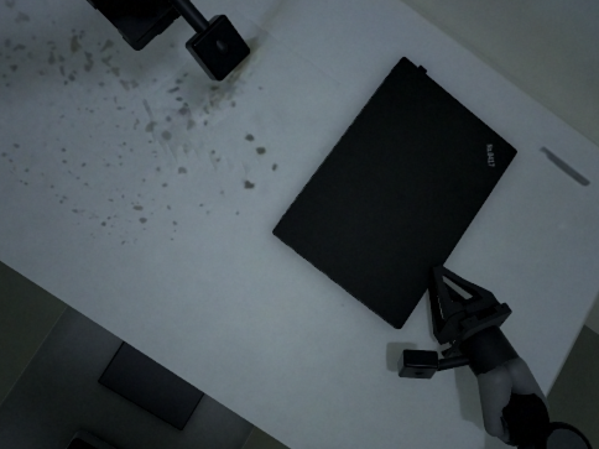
How far away does the point at (342, 222) sit from the point where this was shot? Roughly is fine. Say it as you would aloud.
seventy-five centimetres
What's the z-distance of the point at (228, 421) from the camera? Roughly is fine. Say it as you would aloud.
one hundred eighteen centimetres
The black closed laptop at (409, 161) — depth? Roughly is fine. Say it as you would aloud.
seventy-nine centimetres
The point at (323, 254) is how far from the camera? Roughly is fine. Say it as you would aloud.
seventy-four centimetres
How far away does the point at (411, 271) sit from the point where this was shot? Roughly is fine. Say it as you would aloud.
seventy-seven centimetres
